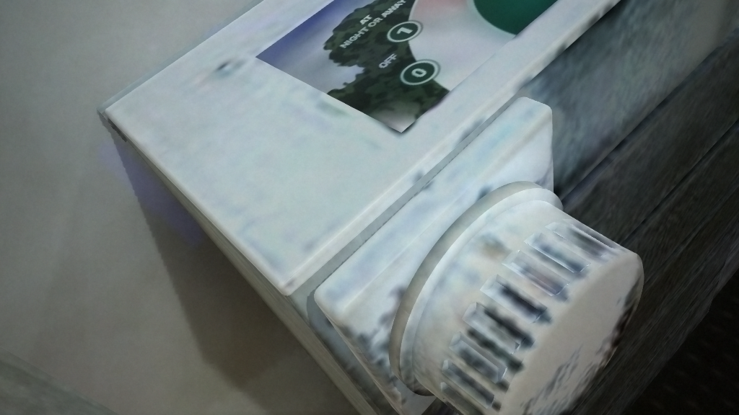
- What's the depth to the white knob at <509, 342>?
- 11.8cm
- Not the pixel distance, the real one: how far is the spot at <504, 225> from the spot at <52, 291>?
- 18.9cm
- What's the depth to the spot at <436, 326>?
- 12.8cm
- Let me know how far beyond the spot at <504, 225> the spot at <52, 291> sits along the viewing direction.
- 9.2cm
- How far away from the viewer does the spot at <212, 351> sit?
- 30.1cm
- I want to know how far the spot at <99, 179> is from the camera.
- 21.5cm
- camera distance: the spot at <95, 336> less than the spot at <517, 38>?
- No
